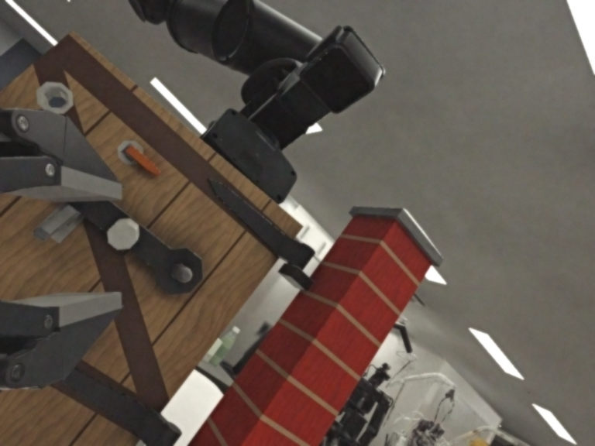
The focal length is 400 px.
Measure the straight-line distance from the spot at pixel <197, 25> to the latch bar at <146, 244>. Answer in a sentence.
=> Taking depth into account, the spot at pixel <197, 25> and the latch bar at <146, 244> are 0.369m apart.
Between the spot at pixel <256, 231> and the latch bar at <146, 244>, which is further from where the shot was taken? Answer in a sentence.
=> Of the latch bar at <146, 244> and the spot at pixel <256, 231>, the one with the larger depth is the spot at pixel <256, 231>.
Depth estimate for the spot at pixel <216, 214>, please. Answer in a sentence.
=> Seen from the camera, the spot at pixel <216, 214> lies at a depth of 0.241m.
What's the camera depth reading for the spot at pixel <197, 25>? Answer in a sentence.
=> The spot at pixel <197, 25> lies at roughly 0.485m from the camera.
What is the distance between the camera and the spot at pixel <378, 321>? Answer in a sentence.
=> The depth of the spot at pixel <378, 321> is 0.227m.
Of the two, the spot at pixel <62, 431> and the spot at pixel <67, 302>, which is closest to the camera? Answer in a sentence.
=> Of the spot at pixel <62, 431> and the spot at pixel <67, 302>, the shallower in depth is the spot at pixel <67, 302>.
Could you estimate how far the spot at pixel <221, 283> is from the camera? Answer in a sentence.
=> The distance between the lens and the spot at pixel <221, 283> is 0.242m.
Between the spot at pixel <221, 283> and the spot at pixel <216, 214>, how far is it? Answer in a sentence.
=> The real-world distance between the spot at pixel <216, 214> and the spot at pixel <221, 283> is approximately 0.042m.
